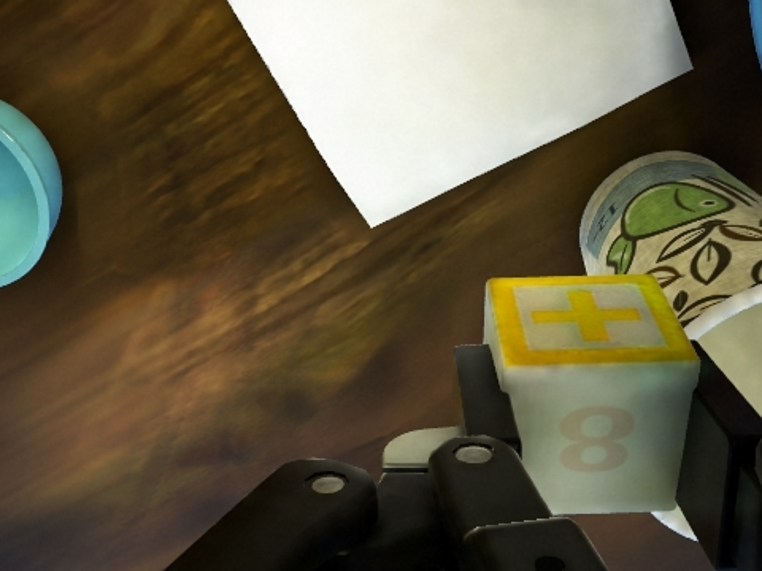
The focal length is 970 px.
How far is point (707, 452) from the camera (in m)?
0.140
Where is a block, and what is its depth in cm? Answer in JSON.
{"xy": [602, 416], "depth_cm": 14.7}
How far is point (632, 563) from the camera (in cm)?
43.4
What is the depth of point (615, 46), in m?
0.310
